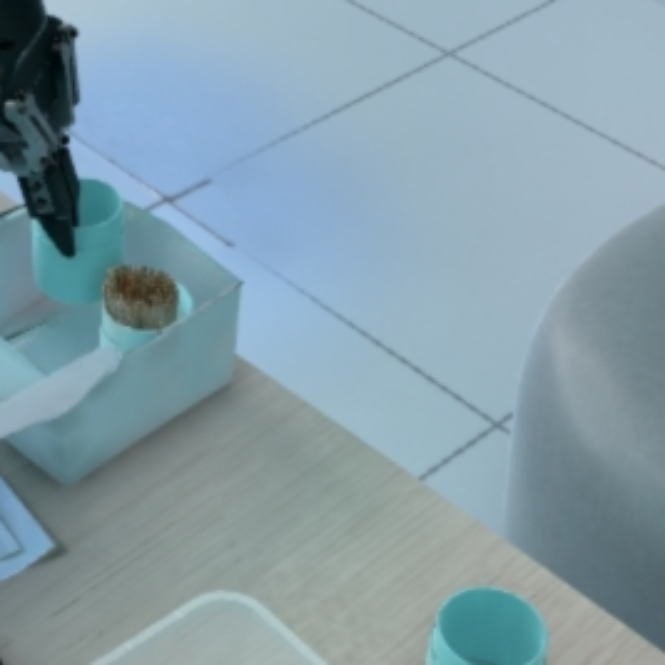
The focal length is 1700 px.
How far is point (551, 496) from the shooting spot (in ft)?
3.476

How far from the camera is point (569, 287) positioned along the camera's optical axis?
1.126 m

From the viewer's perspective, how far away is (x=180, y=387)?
3.019 ft

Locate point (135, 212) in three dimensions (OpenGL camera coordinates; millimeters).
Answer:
(-112, 68, -964)

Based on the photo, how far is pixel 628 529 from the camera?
997 millimetres

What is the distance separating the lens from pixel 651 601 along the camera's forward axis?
0.995 meters

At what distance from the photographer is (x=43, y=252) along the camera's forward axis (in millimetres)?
917

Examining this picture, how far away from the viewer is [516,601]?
789 mm

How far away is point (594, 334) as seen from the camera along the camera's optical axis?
3.505 feet

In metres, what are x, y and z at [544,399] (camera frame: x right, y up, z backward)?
(0.130, -0.041, -1.070)

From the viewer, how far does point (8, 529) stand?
2.820ft

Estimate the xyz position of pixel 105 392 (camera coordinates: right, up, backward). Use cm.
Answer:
(-11.6, -3.1, -86.9)
